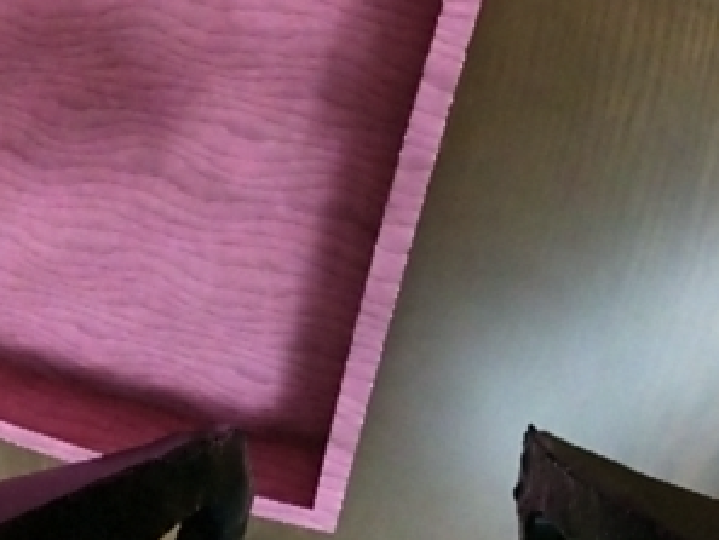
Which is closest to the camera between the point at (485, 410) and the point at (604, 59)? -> The point at (604, 59).
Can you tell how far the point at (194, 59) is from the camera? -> 160 mm.
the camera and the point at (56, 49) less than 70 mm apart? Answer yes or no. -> No.
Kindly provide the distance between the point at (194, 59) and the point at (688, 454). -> 234 mm.
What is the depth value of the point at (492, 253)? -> 173 mm.
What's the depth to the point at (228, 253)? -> 175 mm.
